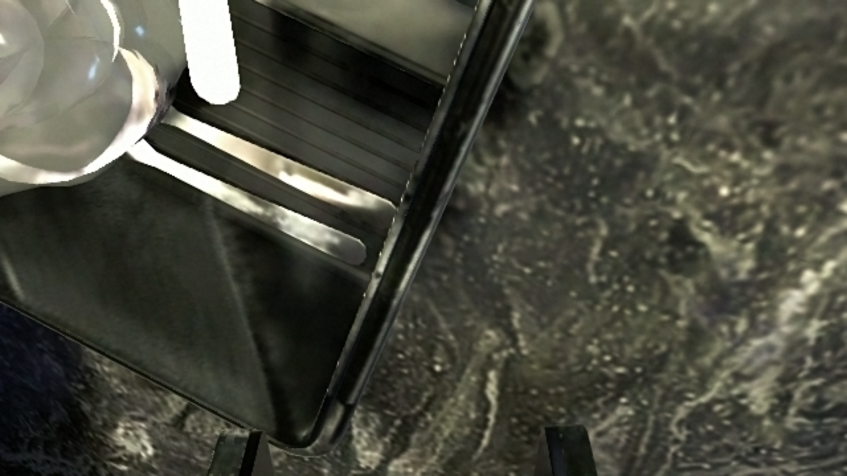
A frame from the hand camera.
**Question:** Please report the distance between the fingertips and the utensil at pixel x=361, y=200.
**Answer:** 13.4 centimeters

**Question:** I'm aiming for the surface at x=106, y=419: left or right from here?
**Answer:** left

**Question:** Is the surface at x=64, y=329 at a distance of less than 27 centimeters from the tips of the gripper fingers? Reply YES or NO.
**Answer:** YES

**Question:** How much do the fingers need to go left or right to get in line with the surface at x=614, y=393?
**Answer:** 7.6 centimeters right

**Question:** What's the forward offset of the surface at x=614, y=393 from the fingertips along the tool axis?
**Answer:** 9.4 centimeters

